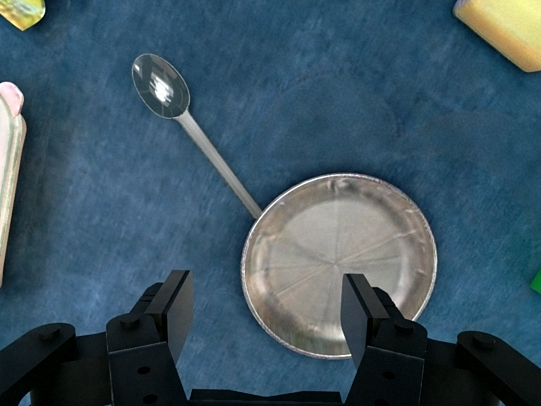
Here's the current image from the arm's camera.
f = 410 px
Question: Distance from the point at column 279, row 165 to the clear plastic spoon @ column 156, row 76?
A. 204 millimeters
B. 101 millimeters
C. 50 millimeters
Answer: B

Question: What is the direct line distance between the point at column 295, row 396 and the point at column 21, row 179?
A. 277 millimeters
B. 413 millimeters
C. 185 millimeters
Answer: A

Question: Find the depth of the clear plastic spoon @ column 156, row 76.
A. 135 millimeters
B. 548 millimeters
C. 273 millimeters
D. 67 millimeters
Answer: C

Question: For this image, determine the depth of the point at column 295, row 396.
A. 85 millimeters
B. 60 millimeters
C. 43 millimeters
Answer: A

